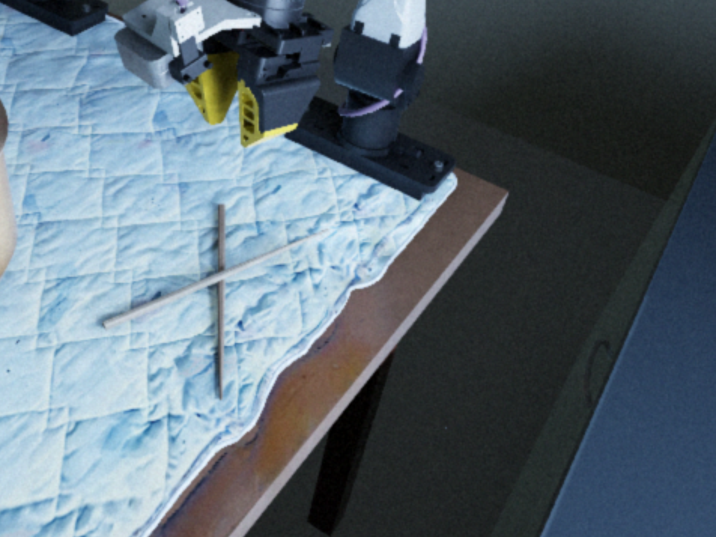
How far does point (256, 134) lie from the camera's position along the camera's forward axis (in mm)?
523

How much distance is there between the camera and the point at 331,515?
52.78 inches

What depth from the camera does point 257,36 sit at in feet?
1.550

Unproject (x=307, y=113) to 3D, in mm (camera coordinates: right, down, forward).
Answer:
(-61, -182, 880)

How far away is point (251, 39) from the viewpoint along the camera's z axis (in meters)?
0.490

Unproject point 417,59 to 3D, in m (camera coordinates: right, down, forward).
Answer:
(0.058, -0.210, 0.761)

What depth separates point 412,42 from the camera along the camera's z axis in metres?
0.743

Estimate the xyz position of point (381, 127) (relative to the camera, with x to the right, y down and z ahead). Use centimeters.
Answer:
(2.3, -15.3, 81.6)

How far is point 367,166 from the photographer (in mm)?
840

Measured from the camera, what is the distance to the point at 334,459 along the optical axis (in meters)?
1.231

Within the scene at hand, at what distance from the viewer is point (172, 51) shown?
43.8 cm

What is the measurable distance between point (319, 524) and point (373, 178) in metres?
0.784

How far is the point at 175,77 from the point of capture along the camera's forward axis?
454 mm
